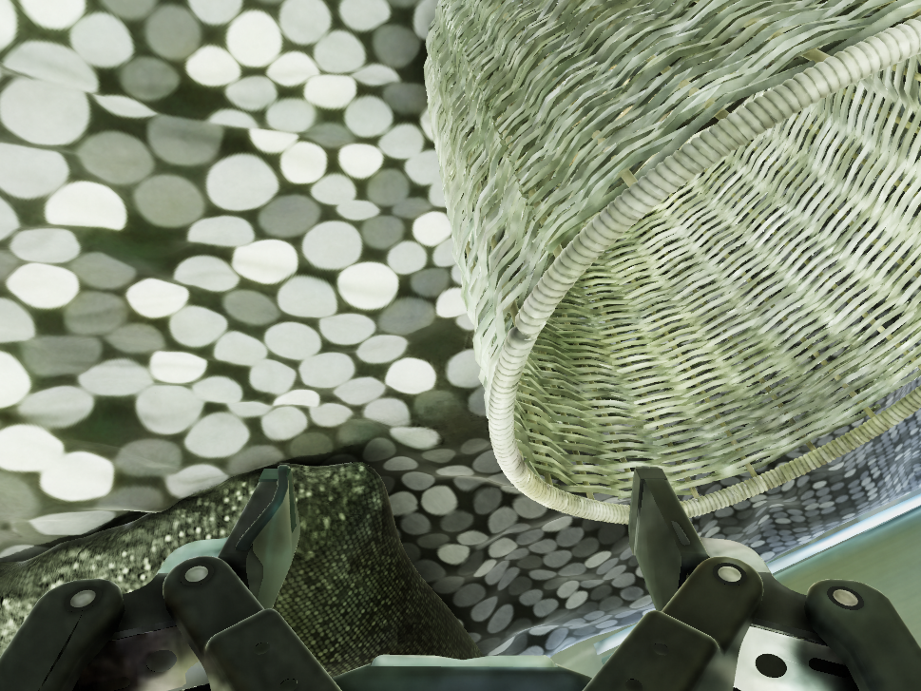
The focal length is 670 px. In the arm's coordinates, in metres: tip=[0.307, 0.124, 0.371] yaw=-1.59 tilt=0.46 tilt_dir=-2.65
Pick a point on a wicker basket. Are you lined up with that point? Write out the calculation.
Wicker basket: pixel (556, 0)
Spot straight below the gripper: (343, 57)
Offset right in the picture ≈ 0.085 m
Offset up in the picture ≈ 0.066 m
Picture right, in the arm's axes = (cos(yaw), sin(yaw)) = (cos(-1.59), sin(-1.59)) = (-0.019, -1.000)
Picture up, in the arm's axes = (-sin(yaw), cos(yaw)) = (1.000, -0.019)
Move = offset right × picture right + offset up × picture up = 0.085 × (-0.019, -1.000) + 0.066 × (1.000, -0.019) = (0.064, -0.086) m
New position = tip + move = (0.307, 0.124) + (0.064, -0.086) = (0.371, 0.038) m
Distance to move = √(0.064² + (-0.086)²) = 0.107 m
Lined up (within 0.02 m)? 0.107 ≥ 0.02, so no
